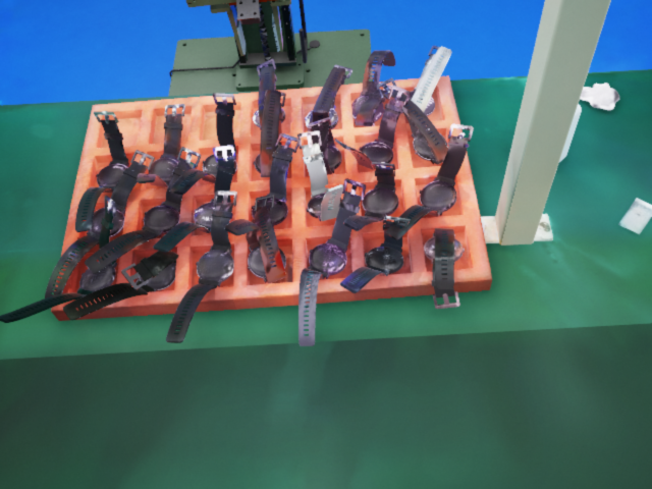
### closer one? the spot at (173, 19) / the spot at (333, 63)
spot at (333, 63)

### Not the pixel distance, the real one: how far is the spot at (504, 58) from the spot at (333, 63)? (Unit: m) Leave out the unit.
0.6

### How far back from the spot at (416, 263) is the spot at (504, 58) along the optical axis? (Unit: m) Leave out the unit.
1.3

